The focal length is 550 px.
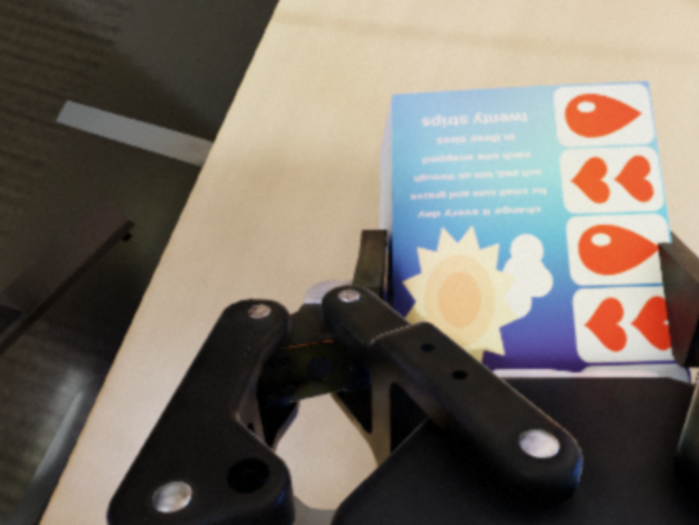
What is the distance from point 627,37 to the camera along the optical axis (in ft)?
0.880

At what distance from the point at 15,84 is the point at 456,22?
123.3cm

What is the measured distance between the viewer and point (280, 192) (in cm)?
25.9

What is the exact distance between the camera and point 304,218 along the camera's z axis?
0.253m

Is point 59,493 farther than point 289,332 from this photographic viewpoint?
Yes

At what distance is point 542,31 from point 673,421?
23.9 cm

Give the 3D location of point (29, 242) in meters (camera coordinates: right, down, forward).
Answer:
(-0.609, -0.035, 1.111)

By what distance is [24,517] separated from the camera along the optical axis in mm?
943

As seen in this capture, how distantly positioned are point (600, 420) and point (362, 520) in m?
0.042

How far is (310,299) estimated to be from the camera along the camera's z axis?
0.130 m

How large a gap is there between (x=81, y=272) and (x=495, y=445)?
1.033 metres

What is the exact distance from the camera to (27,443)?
3.230 feet

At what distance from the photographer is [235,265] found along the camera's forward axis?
0.249 m

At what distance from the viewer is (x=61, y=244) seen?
0.992 metres

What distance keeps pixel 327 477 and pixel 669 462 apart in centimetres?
16.1

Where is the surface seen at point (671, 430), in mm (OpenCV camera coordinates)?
(50, 26, 81)

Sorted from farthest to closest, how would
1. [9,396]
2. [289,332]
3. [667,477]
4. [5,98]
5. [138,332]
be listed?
[5,98], [9,396], [138,332], [289,332], [667,477]

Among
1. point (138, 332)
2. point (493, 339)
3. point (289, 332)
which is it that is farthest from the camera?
point (138, 332)

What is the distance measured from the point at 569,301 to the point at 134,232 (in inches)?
41.94

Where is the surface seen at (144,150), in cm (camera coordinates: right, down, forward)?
(-40.4, -22.0, 115.4)

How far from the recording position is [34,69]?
1.241 m

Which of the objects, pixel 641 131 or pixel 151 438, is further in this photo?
pixel 641 131

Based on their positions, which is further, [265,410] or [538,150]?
[538,150]
